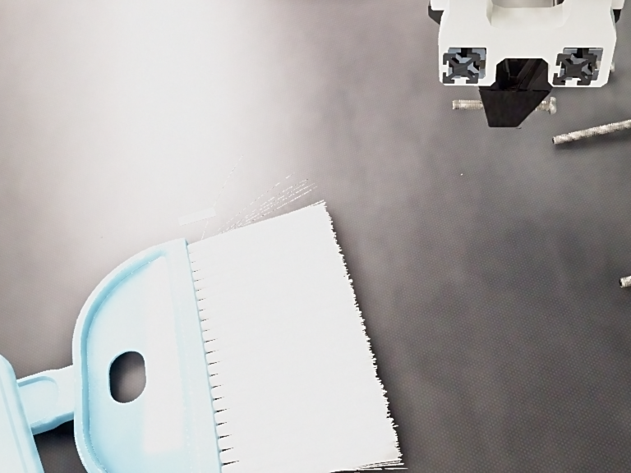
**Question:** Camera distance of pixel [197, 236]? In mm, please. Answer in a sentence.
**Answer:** It's about 336 millimeters away.

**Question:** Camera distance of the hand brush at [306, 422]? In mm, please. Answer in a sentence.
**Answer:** It's about 264 millimeters away.

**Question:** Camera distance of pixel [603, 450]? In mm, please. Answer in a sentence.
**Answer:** It's about 245 millimeters away.

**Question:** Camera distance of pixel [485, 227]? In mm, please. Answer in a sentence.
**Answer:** It's about 310 millimeters away.

